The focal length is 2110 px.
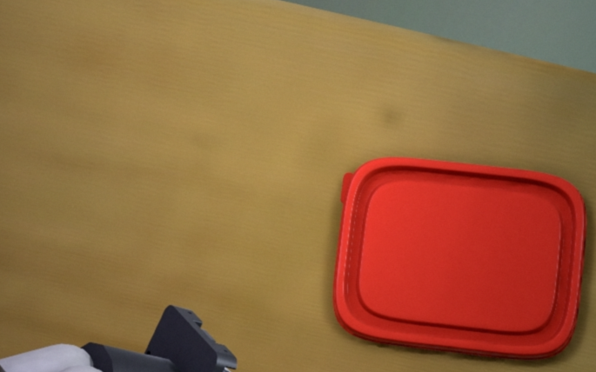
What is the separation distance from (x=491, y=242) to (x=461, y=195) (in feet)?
0.116

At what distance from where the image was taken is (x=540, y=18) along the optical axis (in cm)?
182.7

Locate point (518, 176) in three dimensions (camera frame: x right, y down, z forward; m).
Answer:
(0.138, -0.006, 1.321)

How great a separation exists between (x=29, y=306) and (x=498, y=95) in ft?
1.070

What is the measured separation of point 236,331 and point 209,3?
218mm

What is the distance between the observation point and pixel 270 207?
4.382 ft

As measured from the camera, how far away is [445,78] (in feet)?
4.427

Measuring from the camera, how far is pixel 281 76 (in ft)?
4.450

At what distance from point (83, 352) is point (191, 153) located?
272 millimetres

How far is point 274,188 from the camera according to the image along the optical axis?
1.338 m

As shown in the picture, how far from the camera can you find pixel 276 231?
1.331 m

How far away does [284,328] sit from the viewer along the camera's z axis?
1316mm

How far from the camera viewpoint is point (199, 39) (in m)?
1.366

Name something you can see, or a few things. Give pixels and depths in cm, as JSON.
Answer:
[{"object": "red lid", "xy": [469, 288], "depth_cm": 130.7}]

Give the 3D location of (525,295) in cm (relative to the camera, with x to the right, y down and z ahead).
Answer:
(14.1, 6.8, 130.4)
